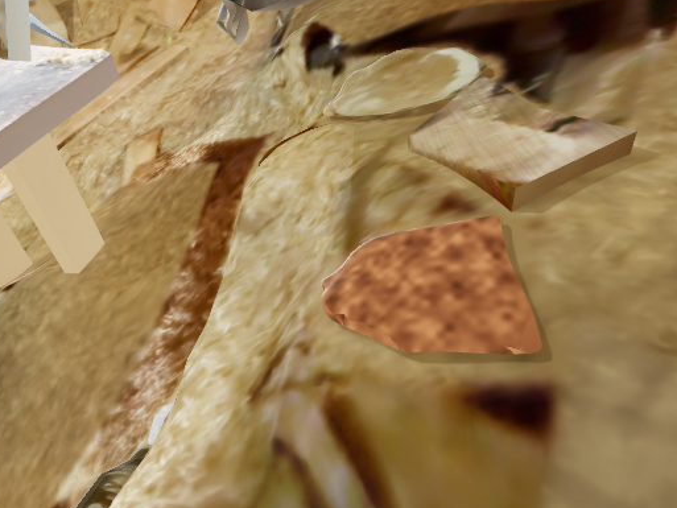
Prompt: Which is nearer to us in this shot, the tan oval disc seen at (x=451, y=73) or the board seen at (x=502, y=140)?
Response: The board.

Prompt: Relative to the camera, is pixel (x=32, y=5) nearer than the flat reddish-orange scrap seen at (x=397, y=293)? (Y/N)
Response: N.

Prompt: If I'm looking through this camera, how far away is pixel (x=144, y=450)?
Response: 62 centimeters.

Prompt: pixel (x=577, y=133) further from lens than pixel (x=378, y=93)
(Y/N)
Response: N.

Prompt: Pixel (x=353, y=300) — depth?
Response: 43 centimeters.

